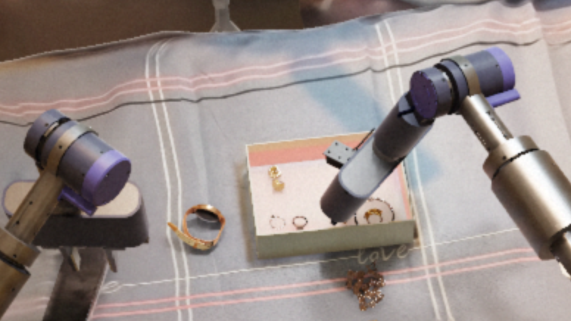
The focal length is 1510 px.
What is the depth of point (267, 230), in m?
2.002
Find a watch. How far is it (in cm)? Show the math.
Location: (211, 215)
Opposite edges: (182, 241), (216, 207)
Apparent size = √((216 − 182)² + (241 − 207)²) = 48 px
Real size ≈ 6.3 cm
Depth = focal length × real size ÷ apparent size = 1510 × 6.3 ÷ 48 = 198.2 cm
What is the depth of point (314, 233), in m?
1.940
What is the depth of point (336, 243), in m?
1.960
